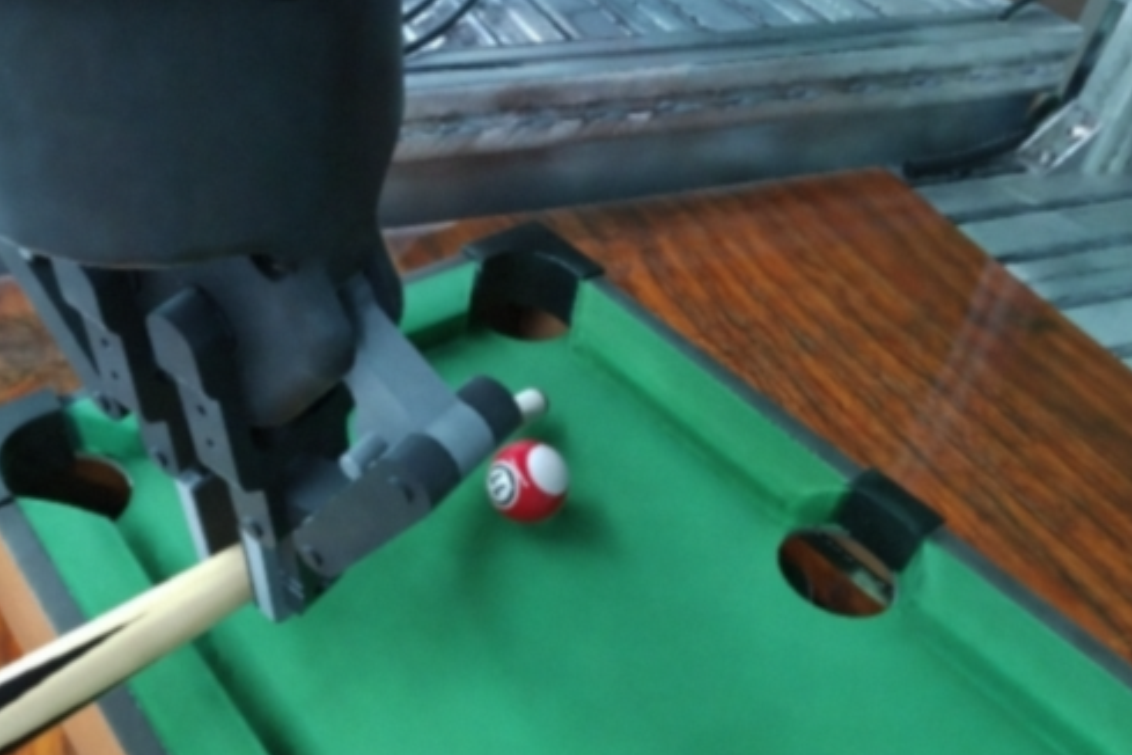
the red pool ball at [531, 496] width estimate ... 24 mm
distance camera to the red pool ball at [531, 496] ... 311 mm
